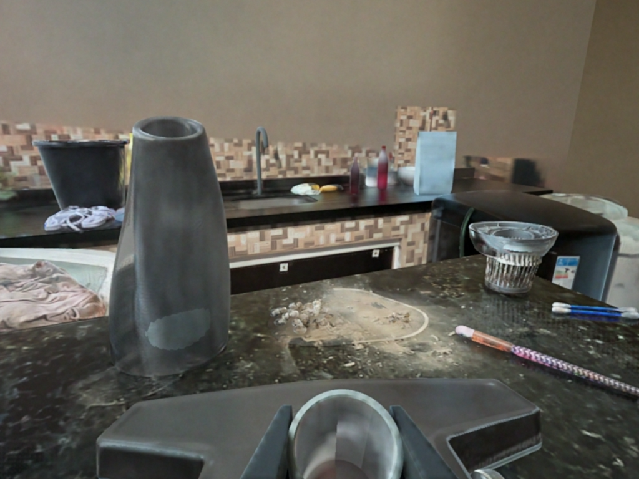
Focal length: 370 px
Distance from the vacuum filter at x=517, y=252 to the black bucket at x=83, y=166?
about 1317 millimetres
Find the depth of the black bucket at x=83, y=166.
about 1228 millimetres
how much further is the vacuum filter at x=517, y=252 than the gray tapered cylinder at x=165, y=280 from the cam
about 130 millimetres
